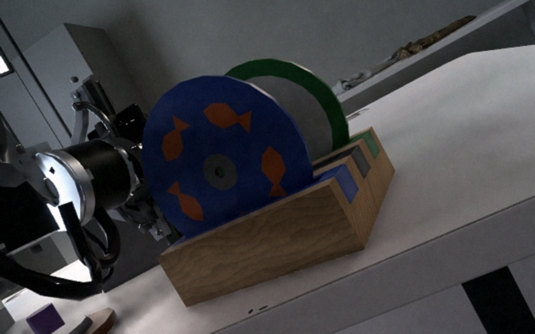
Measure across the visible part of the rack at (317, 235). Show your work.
True size ≈ 17.8 cm
Edges: (180, 297), (395, 170)
Size in pixels = √((395 − 180)² + (297 − 170)²) = 250 px
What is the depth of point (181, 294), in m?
0.29
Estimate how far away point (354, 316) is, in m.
0.21
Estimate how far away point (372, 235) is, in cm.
24.4
